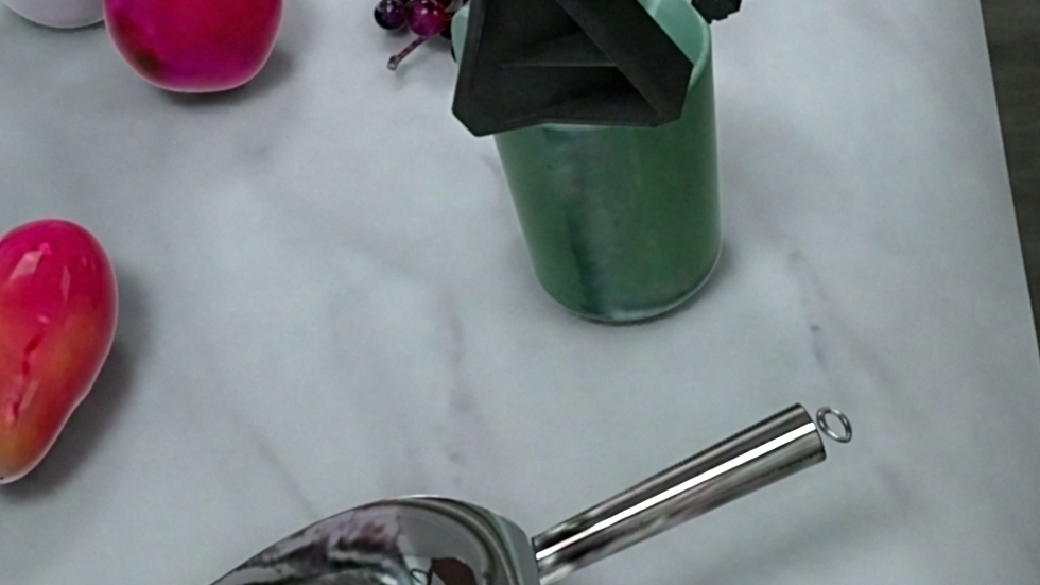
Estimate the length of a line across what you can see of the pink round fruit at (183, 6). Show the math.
Actual span ≈ 7.8 cm
Edges: (103, 6), (283, 6)
Apparent span = 283 − 103 = 180 px
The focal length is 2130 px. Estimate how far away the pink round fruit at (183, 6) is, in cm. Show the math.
Depth = focal length × actual span / apparent span = 2130 × 7.8 / 180 = 92.3 cm
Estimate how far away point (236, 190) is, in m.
0.91
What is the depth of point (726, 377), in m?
0.79
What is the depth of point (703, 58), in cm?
76.1
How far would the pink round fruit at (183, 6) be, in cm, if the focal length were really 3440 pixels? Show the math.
Depth = focal length × actual span / apparent span = 3440 × 7.8 / 180 = 149.1 cm
